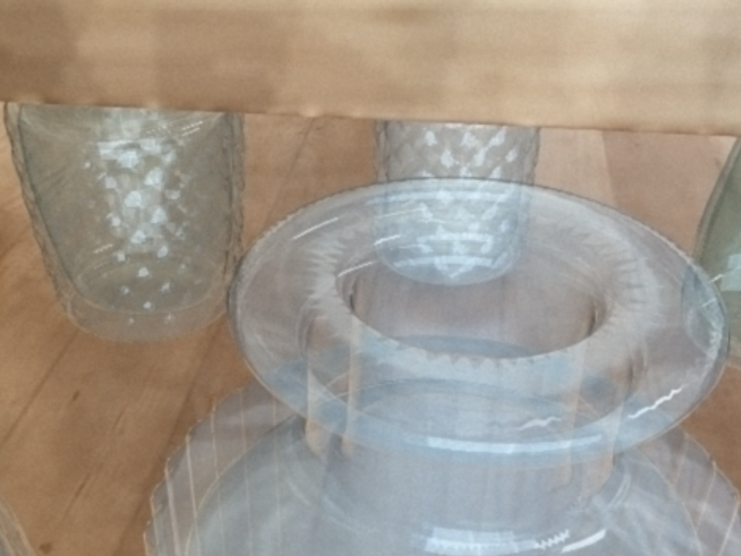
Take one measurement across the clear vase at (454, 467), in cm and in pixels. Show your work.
True span ~ 4.9 cm
Edges: (165, 467), (718, 467)
Apparent span = 718 - 165 = 553 px
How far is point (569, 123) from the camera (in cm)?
7.1
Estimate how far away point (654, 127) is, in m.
0.070
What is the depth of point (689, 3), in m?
0.065
